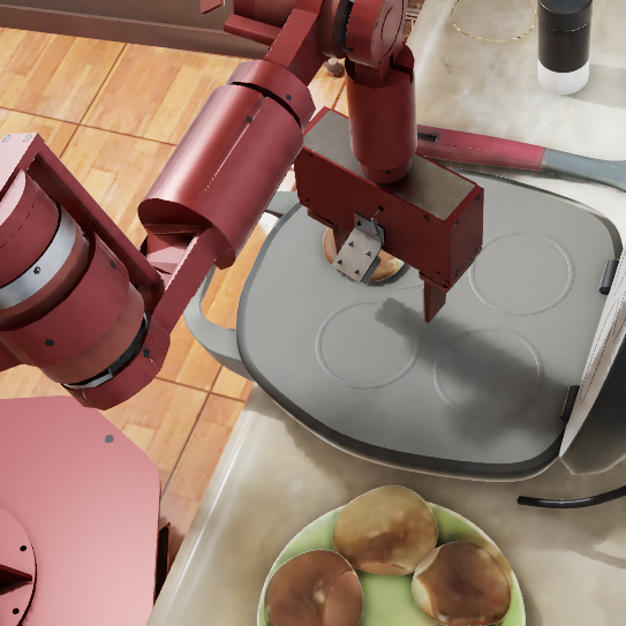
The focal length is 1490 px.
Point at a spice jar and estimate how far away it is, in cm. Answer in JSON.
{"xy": [565, 74], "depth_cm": 138.4}
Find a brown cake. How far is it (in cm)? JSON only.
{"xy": [383, 525], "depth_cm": 114.9}
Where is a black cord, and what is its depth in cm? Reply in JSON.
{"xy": [557, 503], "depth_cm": 112.1}
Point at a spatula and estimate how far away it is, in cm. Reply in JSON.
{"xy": [458, 143], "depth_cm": 136.9}
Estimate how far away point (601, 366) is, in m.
1.026
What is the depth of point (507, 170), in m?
1.365
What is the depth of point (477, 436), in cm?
114.4
